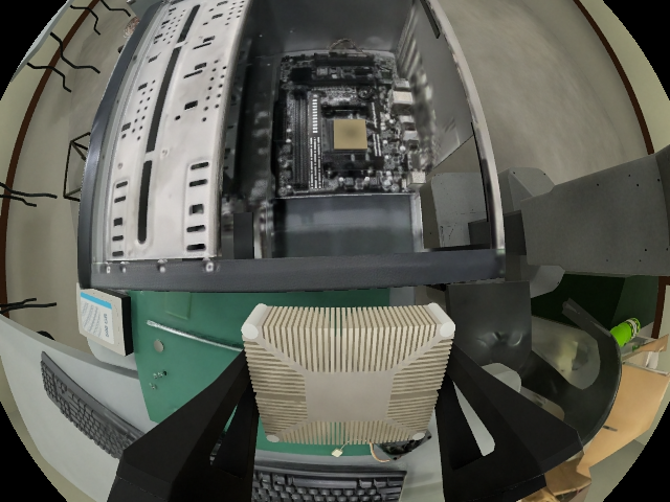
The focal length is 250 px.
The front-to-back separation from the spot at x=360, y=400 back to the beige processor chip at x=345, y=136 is 19 cm.
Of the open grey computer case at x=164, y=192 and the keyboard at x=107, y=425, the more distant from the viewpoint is the keyboard.
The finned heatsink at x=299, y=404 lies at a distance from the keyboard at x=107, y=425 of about 59 cm.
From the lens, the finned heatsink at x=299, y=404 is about 9 cm away.
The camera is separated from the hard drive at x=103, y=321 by 28 cm.
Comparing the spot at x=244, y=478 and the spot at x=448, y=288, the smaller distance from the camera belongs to the spot at x=244, y=478.
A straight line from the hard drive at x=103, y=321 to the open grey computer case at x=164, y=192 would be 34 cm long.
